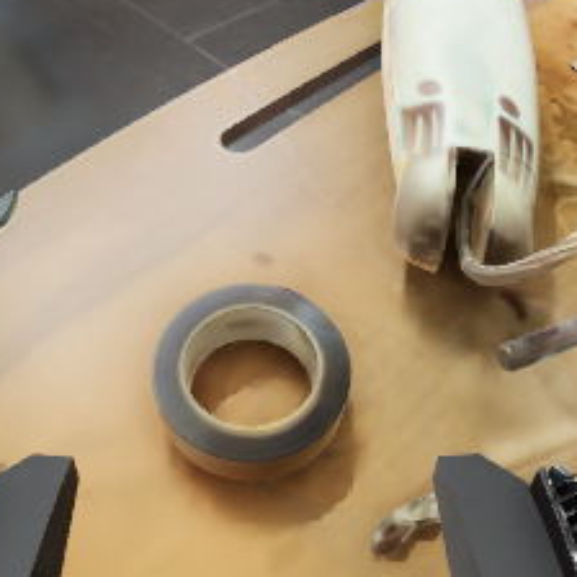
[INFO] the tape roll located at <279, 320> est. width: 0.055 meters
[INFO] depth at the tape roll located at <279, 320>: 0.180 meters
[INFO] true distance the tape roll located at <279, 320> to the white plastic appliance housing located at <446, 150>: 0.075 meters
